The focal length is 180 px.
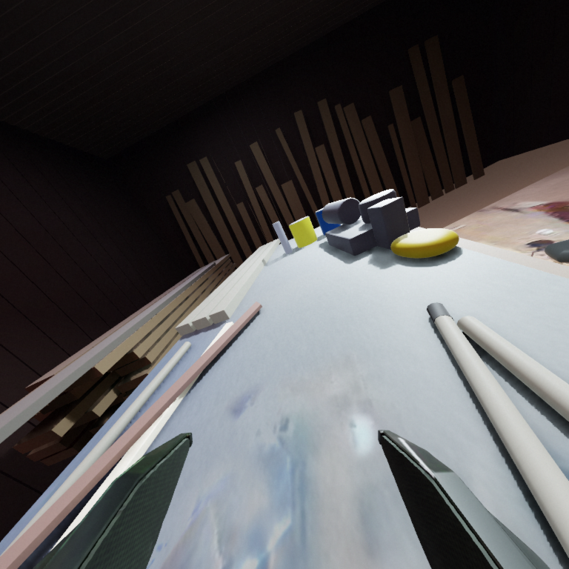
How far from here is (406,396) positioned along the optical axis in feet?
0.51

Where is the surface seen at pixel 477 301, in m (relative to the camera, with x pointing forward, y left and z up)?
(0.203, -0.215, -0.019)

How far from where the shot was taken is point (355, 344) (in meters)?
0.23

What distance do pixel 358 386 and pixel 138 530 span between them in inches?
6.83

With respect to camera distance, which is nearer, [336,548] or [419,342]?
[336,548]

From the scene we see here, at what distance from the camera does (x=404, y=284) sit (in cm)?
28.5

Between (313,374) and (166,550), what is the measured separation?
0.561ft

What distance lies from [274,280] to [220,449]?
45.3cm

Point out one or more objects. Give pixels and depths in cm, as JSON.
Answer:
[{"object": "yellow flattened ellipsoid", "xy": [418, 241], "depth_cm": 32.3}, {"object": "purple-grey machine", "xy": [380, 230], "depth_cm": 41.7}, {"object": "yellow can", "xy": [301, 233], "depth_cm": 82.3}, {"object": "pale dowel", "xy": [548, 488], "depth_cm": 8.4}, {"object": "dusty-pink strip", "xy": [35, 536], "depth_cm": 16.5}]

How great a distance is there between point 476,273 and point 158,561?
0.42 meters

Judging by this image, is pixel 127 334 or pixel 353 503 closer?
pixel 353 503

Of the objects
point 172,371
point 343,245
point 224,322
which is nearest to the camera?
point 172,371

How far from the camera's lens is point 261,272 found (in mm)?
777

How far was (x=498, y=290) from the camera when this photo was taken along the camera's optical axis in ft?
0.67

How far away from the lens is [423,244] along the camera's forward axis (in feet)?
1.02

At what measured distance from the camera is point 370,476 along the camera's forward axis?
12.3cm

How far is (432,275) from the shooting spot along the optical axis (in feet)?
0.90

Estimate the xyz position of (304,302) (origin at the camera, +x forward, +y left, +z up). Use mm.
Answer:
(376, -42, -37)
